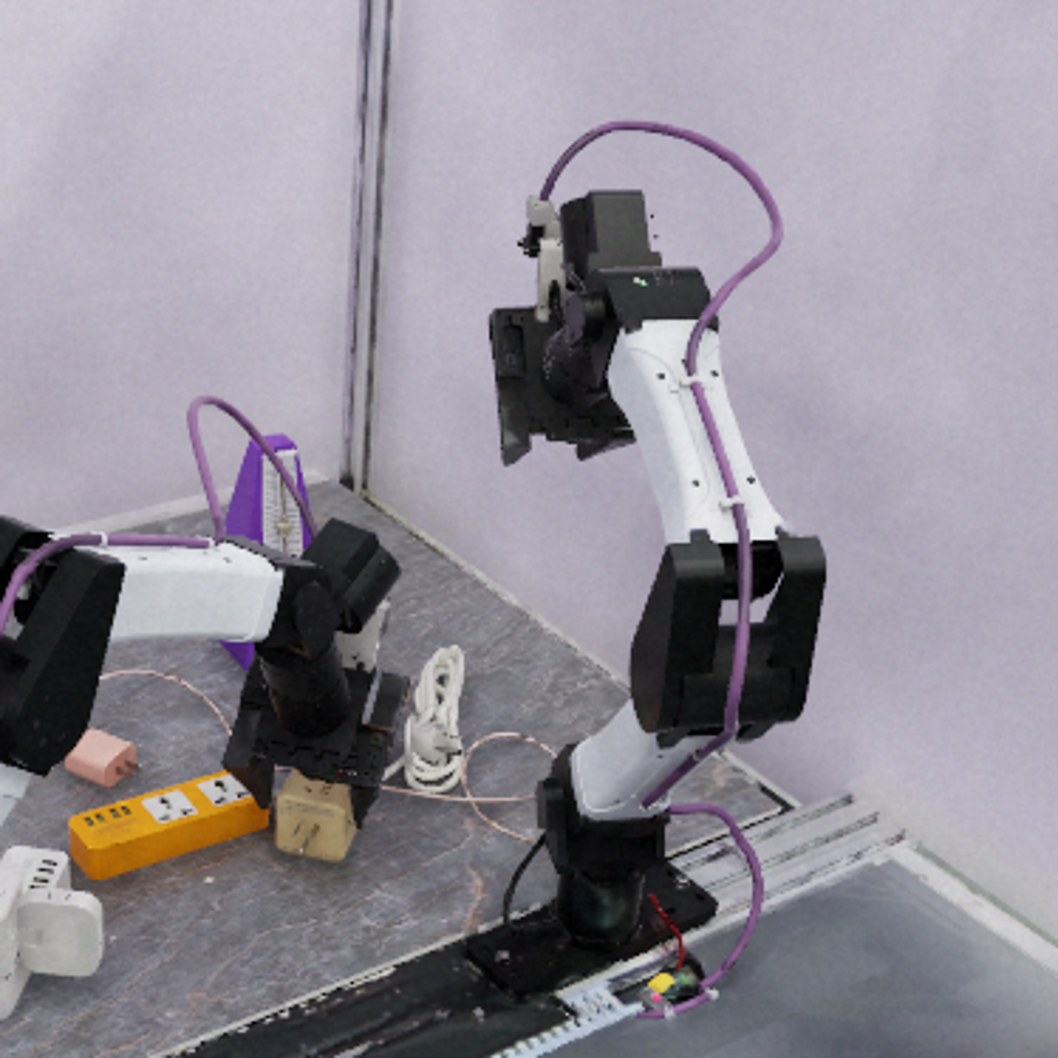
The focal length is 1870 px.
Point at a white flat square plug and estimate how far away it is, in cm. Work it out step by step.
Location: (57, 923)
Opposite edges: (17, 932), (101, 932)
Size in the image = 101 - 17 = 84 px
Physical size ≈ 6.0 cm
Distance from the camera = focal length × physical size / size in the image = 1870 × 6.0 / 84 = 133.6 cm
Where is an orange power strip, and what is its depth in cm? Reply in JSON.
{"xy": [216, 816], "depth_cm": 146.9}
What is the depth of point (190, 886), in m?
1.438
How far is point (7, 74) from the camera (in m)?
1.649
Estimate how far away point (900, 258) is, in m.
1.390
